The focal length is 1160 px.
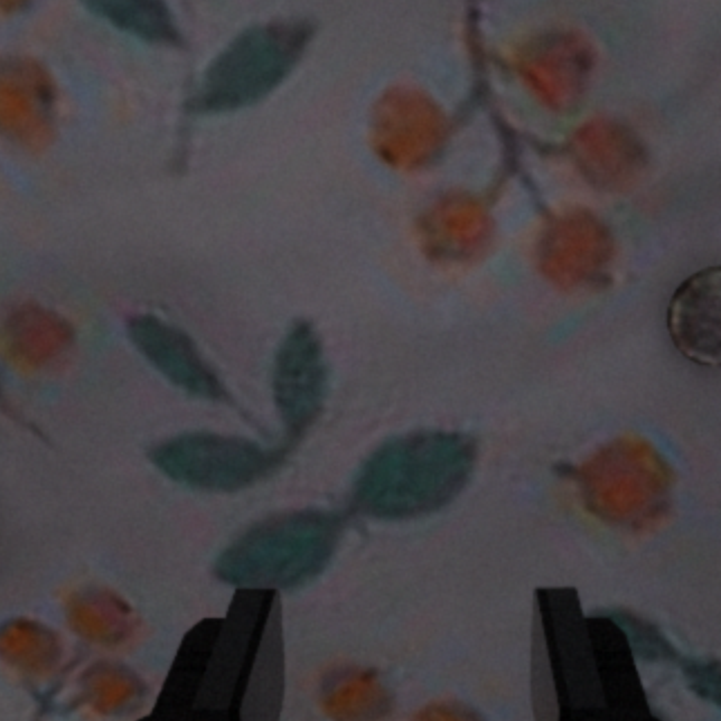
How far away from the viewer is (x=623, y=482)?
0.30m

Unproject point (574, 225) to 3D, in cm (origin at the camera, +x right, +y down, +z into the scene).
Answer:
(5.1, -3.2, 27.9)

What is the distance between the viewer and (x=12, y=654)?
329 millimetres

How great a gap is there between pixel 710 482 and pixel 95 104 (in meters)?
0.18

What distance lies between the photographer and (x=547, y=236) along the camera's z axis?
0.919 ft

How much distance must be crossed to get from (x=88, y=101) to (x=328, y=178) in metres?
0.06

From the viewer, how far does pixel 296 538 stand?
1.019 feet

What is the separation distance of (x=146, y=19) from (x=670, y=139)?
0.404 feet

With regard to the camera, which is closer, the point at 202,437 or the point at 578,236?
the point at 578,236

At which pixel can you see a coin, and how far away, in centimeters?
(708, 323), 28.1 centimeters

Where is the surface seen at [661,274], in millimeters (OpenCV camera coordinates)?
(73, -21, 280)

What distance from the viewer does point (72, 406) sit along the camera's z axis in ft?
1.00

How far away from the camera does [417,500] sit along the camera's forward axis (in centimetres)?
30.4

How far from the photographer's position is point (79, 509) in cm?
31.4

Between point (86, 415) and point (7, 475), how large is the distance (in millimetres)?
29

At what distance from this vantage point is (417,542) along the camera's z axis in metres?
0.31
